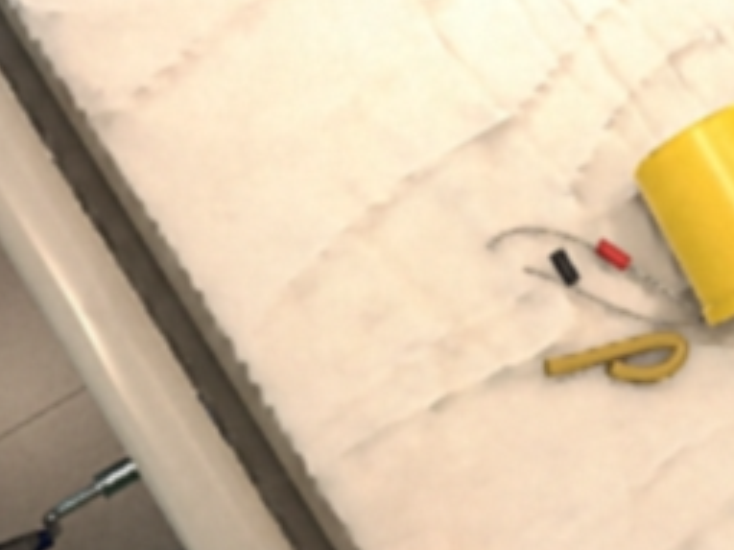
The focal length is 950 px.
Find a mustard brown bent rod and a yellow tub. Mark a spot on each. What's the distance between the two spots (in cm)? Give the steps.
Mustard brown bent rod: pixel (643, 375), depth ≈ 75.5 cm
Yellow tub: pixel (703, 191), depth ≈ 71.5 cm
Gap across the image ≈ 15.0 cm
Depth gap = 75.5 − 71.5 = 4.0 cm
Straight-line distance = √(gap across the image² + depth gap²) = √(15.0² + 4.0²) = 15.5 cm
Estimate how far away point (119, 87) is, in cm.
70.8
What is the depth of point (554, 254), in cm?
76.1
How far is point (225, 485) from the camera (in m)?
0.48
